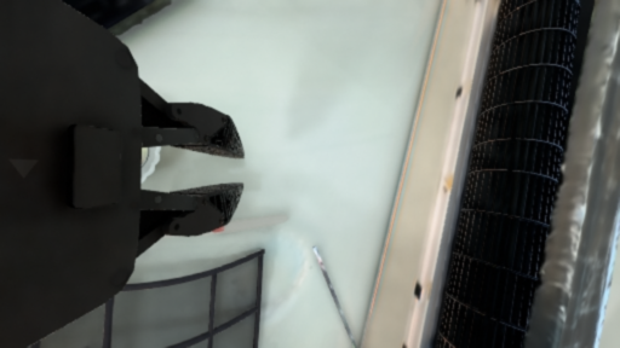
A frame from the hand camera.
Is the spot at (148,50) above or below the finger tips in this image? Above.
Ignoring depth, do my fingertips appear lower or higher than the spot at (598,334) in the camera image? Higher.
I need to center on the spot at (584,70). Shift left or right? Right.
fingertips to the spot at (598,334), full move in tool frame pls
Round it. Right 35 cm, down 16 cm, forward 5 cm.
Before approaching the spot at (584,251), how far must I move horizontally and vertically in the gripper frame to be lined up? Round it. Right 32 cm, down 7 cm.
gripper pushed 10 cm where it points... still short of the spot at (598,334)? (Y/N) N.
